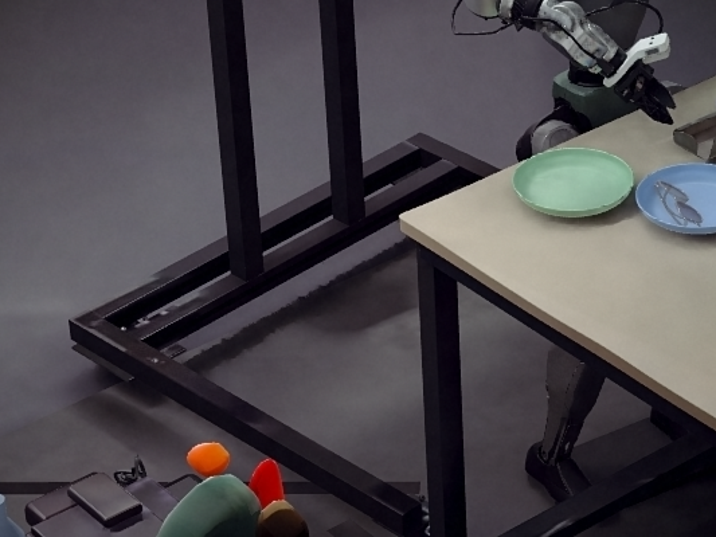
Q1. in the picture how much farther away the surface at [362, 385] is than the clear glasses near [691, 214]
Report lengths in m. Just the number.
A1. 1.06

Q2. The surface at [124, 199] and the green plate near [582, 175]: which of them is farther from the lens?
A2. surface at [124, 199]

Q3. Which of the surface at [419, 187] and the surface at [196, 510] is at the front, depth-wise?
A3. surface at [196, 510]

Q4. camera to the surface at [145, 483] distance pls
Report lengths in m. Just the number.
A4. 3.76

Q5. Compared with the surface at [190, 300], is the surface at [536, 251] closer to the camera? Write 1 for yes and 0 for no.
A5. 1

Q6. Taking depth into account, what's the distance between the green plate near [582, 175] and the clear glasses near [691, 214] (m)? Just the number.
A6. 0.22

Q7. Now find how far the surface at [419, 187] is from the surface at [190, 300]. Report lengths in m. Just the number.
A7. 0.59

